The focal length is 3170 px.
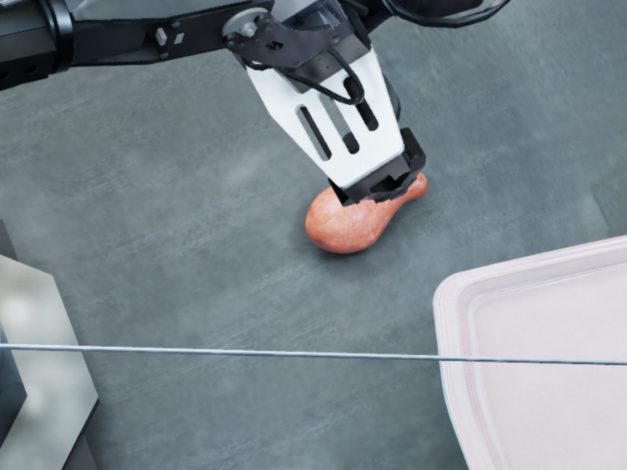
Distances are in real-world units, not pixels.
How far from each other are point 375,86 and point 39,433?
1.062 feet

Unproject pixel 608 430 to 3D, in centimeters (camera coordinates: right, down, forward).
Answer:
(16.4, 10.9, 176.9)

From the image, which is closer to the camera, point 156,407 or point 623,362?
point 623,362

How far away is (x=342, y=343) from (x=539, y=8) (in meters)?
0.260

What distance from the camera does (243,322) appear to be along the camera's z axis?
1933mm

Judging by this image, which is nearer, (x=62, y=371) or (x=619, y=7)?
(x=62, y=371)

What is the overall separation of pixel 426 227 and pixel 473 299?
15.6cm

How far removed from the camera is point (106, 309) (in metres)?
1.942

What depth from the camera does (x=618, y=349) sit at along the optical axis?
178.9 centimetres

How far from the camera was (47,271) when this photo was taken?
76.95 inches

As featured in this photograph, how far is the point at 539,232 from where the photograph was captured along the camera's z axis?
194.7cm

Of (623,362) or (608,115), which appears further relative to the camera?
(608,115)

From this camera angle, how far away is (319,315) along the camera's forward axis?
1.932 metres

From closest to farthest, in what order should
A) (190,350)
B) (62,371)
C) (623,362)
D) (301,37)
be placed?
1. (190,350)
2. (623,362)
3. (301,37)
4. (62,371)

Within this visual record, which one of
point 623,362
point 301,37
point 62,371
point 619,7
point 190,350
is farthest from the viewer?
point 619,7

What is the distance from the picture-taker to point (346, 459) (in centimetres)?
189.2

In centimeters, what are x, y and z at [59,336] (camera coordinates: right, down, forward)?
(-15.2, 6.1, 189.0)

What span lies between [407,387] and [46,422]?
219 mm

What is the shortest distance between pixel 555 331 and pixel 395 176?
0.517 feet

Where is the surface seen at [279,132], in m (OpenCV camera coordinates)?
(-0.021, -0.064, 1.985)

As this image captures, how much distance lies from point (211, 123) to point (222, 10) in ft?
1.337

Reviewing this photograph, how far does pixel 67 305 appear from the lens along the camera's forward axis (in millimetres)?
1944

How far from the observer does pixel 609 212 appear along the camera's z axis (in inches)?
76.77
